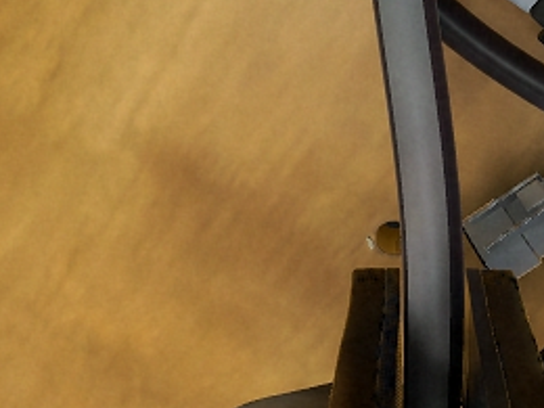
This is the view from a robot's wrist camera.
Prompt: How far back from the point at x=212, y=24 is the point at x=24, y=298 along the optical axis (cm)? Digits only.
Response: 3.4

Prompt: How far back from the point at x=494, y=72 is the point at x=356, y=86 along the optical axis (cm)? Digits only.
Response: 4.1

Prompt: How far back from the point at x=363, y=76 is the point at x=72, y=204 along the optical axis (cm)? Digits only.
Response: 2.8

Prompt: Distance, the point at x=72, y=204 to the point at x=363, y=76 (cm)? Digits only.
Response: 8.4

